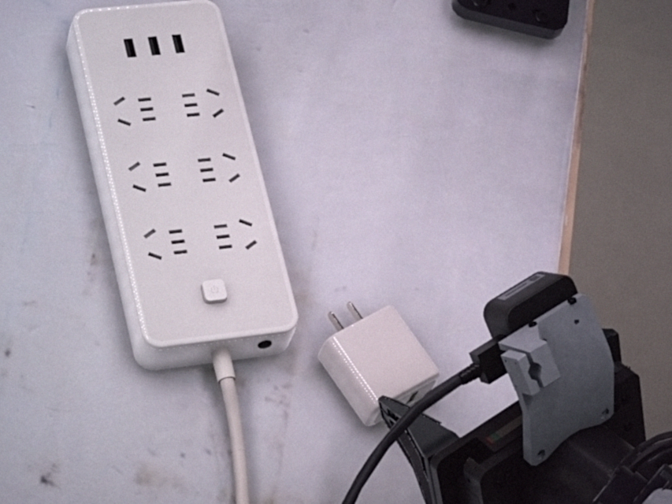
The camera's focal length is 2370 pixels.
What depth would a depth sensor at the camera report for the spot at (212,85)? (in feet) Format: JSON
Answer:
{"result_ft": 4.4}
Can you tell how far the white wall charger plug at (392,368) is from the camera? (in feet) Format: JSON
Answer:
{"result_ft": 4.2}
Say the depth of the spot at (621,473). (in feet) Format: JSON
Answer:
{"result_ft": 3.4}
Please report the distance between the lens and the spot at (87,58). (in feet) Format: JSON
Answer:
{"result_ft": 4.3}
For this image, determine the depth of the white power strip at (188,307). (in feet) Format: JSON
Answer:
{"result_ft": 4.1}
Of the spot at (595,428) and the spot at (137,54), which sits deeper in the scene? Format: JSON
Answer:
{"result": "spot at (137,54)"}
